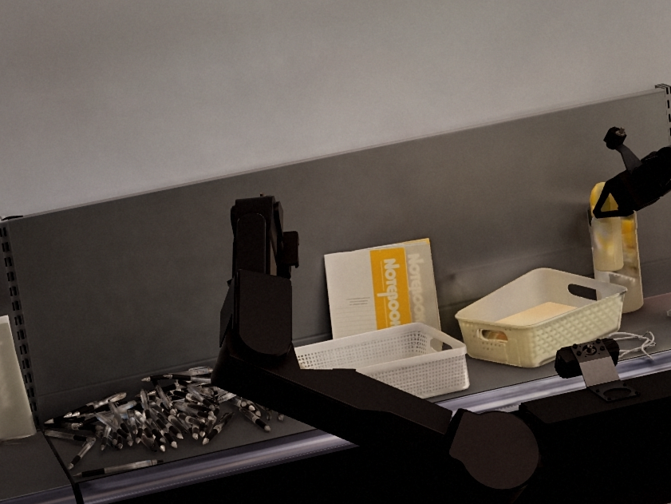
Depth-wise, which is further back, the bottle located at (613, 258) or point (593, 371)?
=> bottle located at (613, 258)
Point (631, 391) — depth? Give it in m. Digits only.
=> 3.09
Now find how far point (494, 295) is from point (499, 422). Give it in m. Digits only.
=> 0.74
Estimate depth: point (246, 331). Give it in m. Digits only.
=> 3.03
which is deeper point (569, 393) or point (494, 295)
=> point (494, 295)
